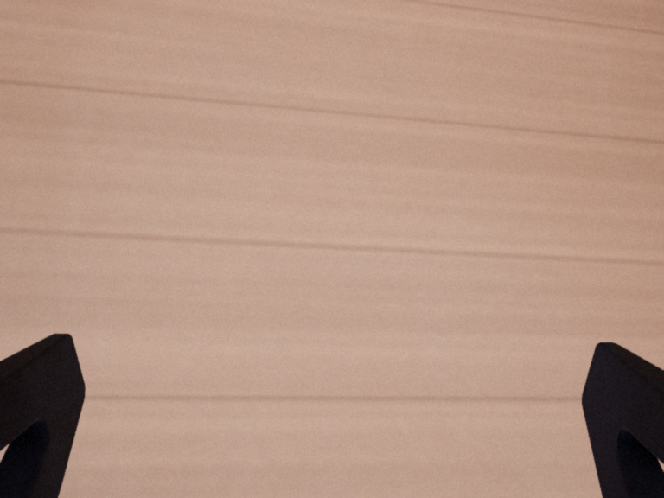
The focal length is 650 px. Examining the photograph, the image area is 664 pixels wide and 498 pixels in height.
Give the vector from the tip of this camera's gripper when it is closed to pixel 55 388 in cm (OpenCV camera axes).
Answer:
(-4.5, 0.2, -0.9)

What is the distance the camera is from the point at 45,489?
4.07 inches

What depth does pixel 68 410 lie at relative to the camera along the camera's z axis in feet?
0.36

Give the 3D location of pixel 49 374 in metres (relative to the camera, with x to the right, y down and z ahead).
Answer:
(-0.045, 0.020, 0.104)

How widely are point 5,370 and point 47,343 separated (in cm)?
1.2

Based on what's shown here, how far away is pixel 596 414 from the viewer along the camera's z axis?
4.36 inches

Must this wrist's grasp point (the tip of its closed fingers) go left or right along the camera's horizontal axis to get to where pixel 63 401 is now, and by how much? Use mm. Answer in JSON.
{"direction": "left", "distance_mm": 45}

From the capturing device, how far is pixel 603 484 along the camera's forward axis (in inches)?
4.22

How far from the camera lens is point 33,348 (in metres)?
0.10

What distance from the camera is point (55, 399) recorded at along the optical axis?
106 millimetres

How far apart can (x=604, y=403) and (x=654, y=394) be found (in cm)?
1.7

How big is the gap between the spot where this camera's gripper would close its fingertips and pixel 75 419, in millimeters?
46

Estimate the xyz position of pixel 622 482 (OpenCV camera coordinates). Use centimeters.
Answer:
(4.5, 3.6, 10.1)

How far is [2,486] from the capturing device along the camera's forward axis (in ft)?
0.33

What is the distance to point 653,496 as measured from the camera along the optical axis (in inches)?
3.86

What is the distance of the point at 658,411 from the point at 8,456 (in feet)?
0.32

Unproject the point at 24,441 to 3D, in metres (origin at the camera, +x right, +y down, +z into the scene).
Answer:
(-0.049, 0.030, 0.103)

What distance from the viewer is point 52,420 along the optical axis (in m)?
0.10

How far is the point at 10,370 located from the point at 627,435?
3.67 inches

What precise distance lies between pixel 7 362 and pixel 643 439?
0.09 meters
